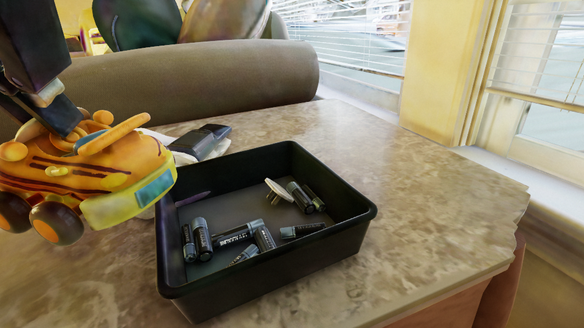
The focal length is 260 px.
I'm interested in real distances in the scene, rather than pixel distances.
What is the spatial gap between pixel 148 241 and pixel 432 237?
0.281m

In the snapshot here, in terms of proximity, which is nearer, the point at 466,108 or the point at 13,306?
the point at 13,306

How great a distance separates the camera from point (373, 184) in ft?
1.108

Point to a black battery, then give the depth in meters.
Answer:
(221, 236), 0.241 meters

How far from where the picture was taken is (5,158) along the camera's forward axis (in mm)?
152

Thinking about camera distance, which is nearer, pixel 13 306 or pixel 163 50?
pixel 13 306

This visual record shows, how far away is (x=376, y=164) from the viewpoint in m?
0.380

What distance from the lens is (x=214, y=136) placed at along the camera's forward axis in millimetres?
424

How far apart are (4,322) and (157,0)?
3.109 ft

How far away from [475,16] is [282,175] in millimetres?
386

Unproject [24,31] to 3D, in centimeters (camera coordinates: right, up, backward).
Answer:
(-11.3, 5.6, -11.1)

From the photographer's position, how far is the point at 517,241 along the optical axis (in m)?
0.279

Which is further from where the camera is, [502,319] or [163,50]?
[163,50]

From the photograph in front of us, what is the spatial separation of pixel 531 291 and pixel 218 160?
55.1 cm

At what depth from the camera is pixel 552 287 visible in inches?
16.19

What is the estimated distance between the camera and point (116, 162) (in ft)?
0.522

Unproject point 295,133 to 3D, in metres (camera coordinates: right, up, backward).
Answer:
(0.007, 0.058, -0.499)

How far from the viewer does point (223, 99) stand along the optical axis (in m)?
0.615
